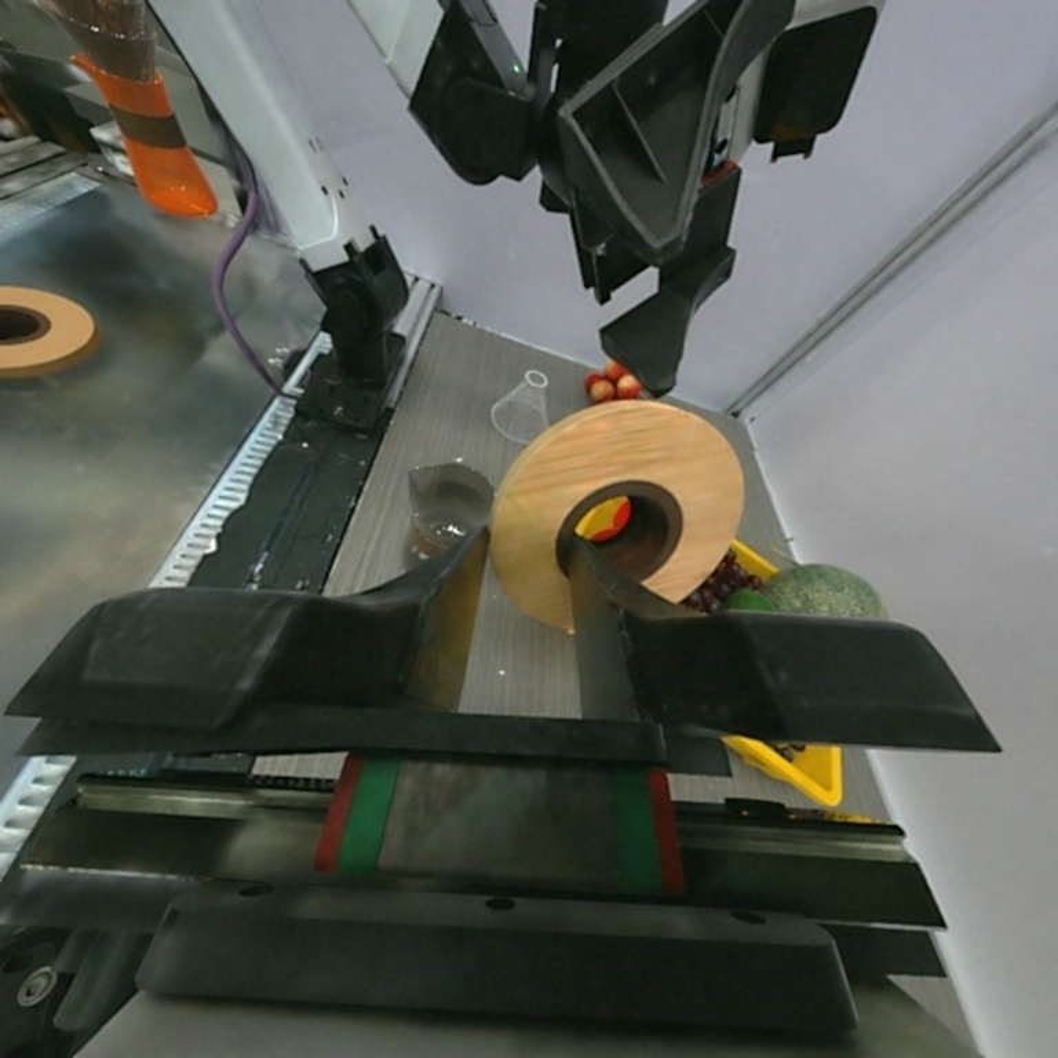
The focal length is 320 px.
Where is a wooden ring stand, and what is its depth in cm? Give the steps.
Position in the image: (700, 478)
Edges: (489, 541), (742, 477)
Size in the image = √((742 - 489)² + (541 - 477)²) = 261 px
Physical size ≈ 11.5 cm
Depth = focal length · physical size / size in the image = 320 · 11.5 / 261 = 14.1 cm
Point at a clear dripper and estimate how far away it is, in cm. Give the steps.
Position in the image: (531, 408)
Edges: (503, 435), (543, 394)
Size in the image = √((543 - 503)² + (435 - 394)²) = 57 px
Physical size ≈ 8.5 cm
Depth = focal length · physical size / size in the image = 320 · 8.5 / 57 = 47.7 cm
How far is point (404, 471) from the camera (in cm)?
41.1
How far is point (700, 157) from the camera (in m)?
0.13
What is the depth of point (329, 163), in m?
0.27
